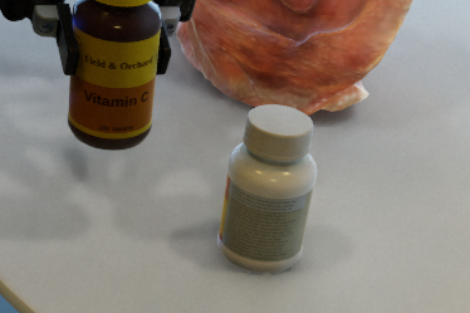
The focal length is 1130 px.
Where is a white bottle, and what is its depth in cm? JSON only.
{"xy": [264, 190], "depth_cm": 66.9}
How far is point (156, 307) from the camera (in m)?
0.66
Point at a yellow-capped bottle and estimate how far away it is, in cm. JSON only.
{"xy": [118, 91], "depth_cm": 64.2}
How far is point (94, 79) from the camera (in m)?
0.64
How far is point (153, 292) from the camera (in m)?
0.67
